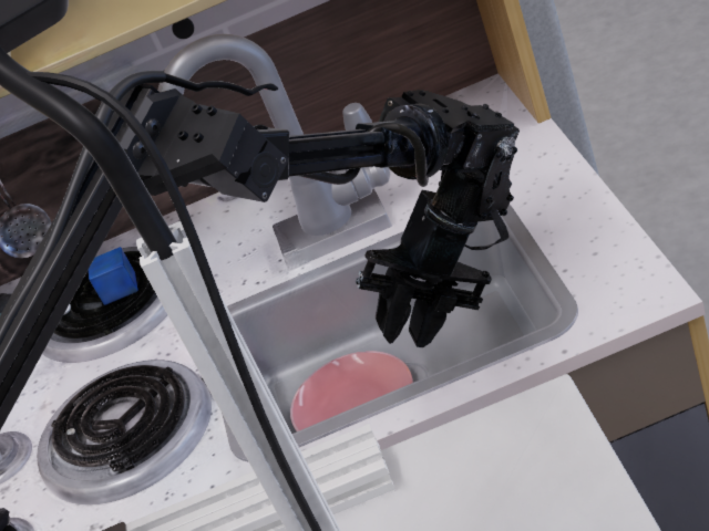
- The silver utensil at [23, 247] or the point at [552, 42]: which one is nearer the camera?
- the silver utensil at [23, 247]
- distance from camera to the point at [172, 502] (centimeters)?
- 86.2 cm
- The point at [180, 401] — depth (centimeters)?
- 91.4 cm
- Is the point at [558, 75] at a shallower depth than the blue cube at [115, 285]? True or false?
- false
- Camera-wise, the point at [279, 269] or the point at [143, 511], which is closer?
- the point at [143, 511]
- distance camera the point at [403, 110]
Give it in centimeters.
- 81.8 cm
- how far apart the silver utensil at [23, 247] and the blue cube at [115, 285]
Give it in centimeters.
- 9.9 cm
